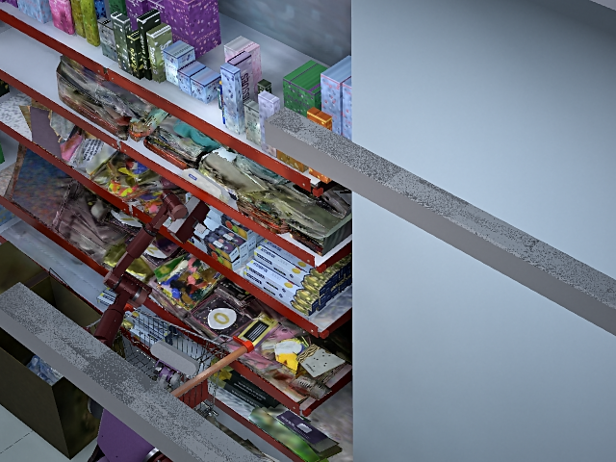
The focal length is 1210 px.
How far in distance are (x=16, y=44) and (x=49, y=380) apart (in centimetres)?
143.4

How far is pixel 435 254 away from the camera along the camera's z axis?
349.2 cm

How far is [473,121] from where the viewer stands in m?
3.096

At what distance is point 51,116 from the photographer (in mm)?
5014

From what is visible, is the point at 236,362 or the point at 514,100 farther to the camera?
the point at 236,362

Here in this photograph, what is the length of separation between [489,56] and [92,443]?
292.7cm

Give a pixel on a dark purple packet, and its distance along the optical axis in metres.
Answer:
(313, 433), 4.612 metres

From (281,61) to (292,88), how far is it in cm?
34.6

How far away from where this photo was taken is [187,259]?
4.790m

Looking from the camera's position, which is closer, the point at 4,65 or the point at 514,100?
the point at 514,100

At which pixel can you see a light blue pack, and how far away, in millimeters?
[234,122], 3931 millimeters

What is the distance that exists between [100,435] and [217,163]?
1042 mm

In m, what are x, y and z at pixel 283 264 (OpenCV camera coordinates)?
(-0.087, 0.118, 4.286)

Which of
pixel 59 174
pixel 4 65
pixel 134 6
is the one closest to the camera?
pixel 134 6

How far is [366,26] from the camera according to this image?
10.460 ft

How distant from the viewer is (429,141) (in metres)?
3.253

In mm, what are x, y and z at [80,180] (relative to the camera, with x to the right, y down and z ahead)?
(-917, -203, 4878)

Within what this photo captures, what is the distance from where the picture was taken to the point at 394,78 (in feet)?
10.560

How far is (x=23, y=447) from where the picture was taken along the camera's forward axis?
5157mm
